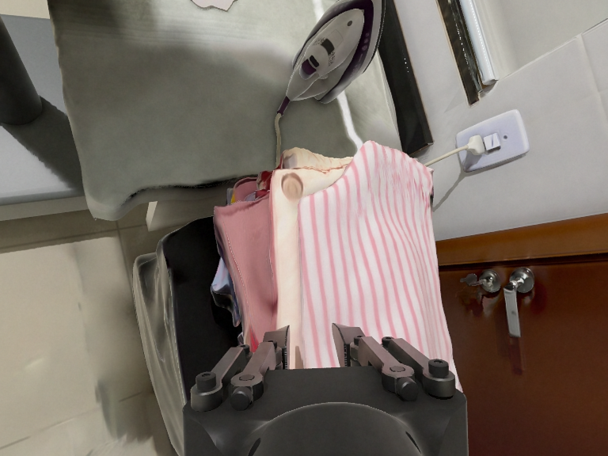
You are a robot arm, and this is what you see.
In the depth comparison of the white wall socket near (509,148) and the point at (69,139), the closer one is the white wall socket near (509,148).
The camera's distance to the point at (471,106) comes out to 61.3 cm.
The actual distance between the cream power cord near (473,144) and the point at (317,293) is close to 49.1 cm.
Of the point at (302,126) and the point at (550,199), the more distant from the viewpoint is the point at (302,126).
The range from the camera to the cream power cord near (473,144) is 58.7 cm.
From the lens, the point at (317,293) is about 24.4 cm away.
Given the point at (406,363) and the point at (253,426), the farther one from the lens is the point at (406,363).
